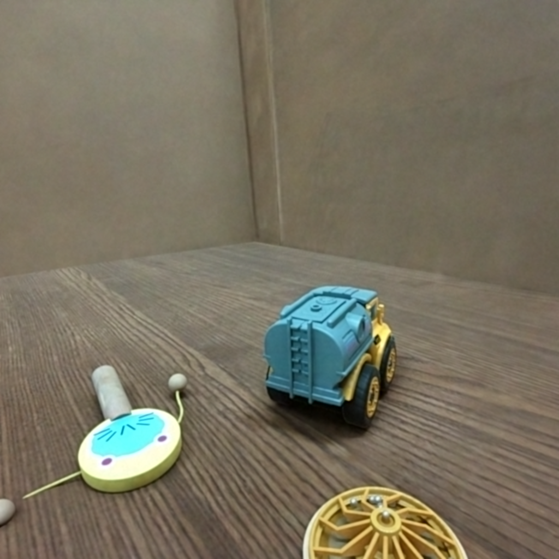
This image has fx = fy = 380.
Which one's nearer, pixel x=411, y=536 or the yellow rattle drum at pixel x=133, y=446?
Pixel x=411, y=536 is closest.
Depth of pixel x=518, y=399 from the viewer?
It's about 23.7 cm away.
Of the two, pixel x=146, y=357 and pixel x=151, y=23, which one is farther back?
Pixel x=151, y=23 is the more distant one.
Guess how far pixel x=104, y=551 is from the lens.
14.9 cm or so.
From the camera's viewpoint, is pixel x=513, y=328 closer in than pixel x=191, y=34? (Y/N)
Y
